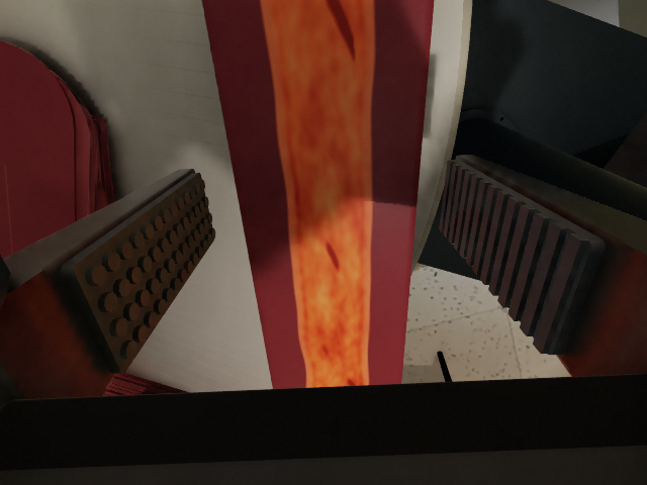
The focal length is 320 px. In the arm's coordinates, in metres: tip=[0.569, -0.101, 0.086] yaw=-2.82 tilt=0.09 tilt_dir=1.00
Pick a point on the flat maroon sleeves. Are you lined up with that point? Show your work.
Flat maroon sleeves: at (91, 152)
Going straight down, the gripper lands at: (332, 150)
Error right in the picture: about -0.118 m
Error up in the picture: about 0.003 m
Picture right, in the arm's axes = (cos(yaw), sin(yaw)) = (cos(-2.82), sin(-2.82)) = (-0.949, -0.316)
Picture up, in the arm's axes = (-sin(yaw), cos(yaw)) = (0.316, -0.949)
Move = error right * picture right + error up * picture up = -0.118 * (-0.949, -0.316) + 0.003 * (0.316, -0.949) = (0.113, 0.034) m
Target = tip + move = (0.569, -0.101) + (0.113, 0.034) = (0.682, -0.067) m
Distance to move = sqrt(0.113^2 + 0.034^2) = 0.118 m
Lined up (within 0.02 m)? 0.118 >= 0.02, so no
